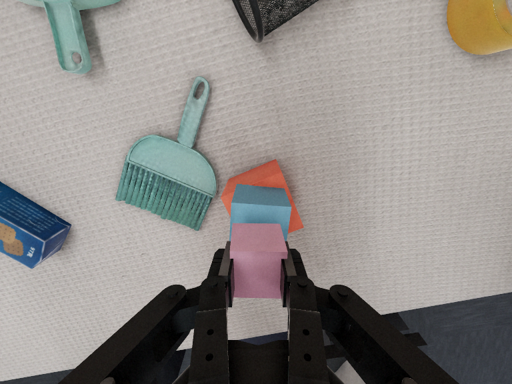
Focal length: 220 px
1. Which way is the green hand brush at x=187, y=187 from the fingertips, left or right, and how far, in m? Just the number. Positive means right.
-0.091
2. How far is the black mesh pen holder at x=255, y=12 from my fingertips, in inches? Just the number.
7.5
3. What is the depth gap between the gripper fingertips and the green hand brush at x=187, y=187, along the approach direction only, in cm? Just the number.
15.2
